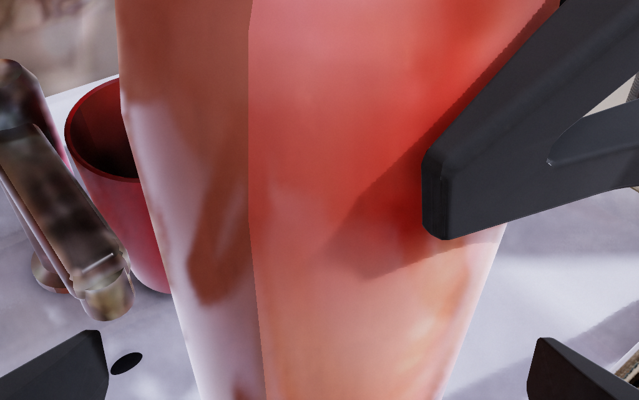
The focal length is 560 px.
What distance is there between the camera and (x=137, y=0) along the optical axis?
6.4 centimetres

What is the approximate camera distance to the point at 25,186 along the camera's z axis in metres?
0.22

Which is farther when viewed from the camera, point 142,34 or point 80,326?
point 80,326

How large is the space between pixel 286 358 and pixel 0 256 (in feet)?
0.99

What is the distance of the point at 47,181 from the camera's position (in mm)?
226

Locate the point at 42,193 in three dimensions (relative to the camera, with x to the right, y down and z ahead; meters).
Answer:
(-0.110, -0.003, 0.222)

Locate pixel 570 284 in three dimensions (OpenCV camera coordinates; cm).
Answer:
(15.1, 5.1, 33.7)

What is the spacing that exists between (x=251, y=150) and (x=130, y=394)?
0.982ft

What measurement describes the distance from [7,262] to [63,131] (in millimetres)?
84

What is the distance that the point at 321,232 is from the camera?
0.228 ft

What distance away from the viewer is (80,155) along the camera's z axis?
26.9cm

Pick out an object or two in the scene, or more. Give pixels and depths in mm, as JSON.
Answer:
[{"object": "brownish metal tap", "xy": [39, 175], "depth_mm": 228}]

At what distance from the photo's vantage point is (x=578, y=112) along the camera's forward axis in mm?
61

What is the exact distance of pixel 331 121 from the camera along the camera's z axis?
0.199 ft

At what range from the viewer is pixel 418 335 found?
0.302 feet

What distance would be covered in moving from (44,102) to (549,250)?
0.29 m

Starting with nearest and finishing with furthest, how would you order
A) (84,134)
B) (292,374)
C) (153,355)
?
(292,374), (84,134), (153,355)

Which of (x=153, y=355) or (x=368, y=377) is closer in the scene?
(x=368, y=377)
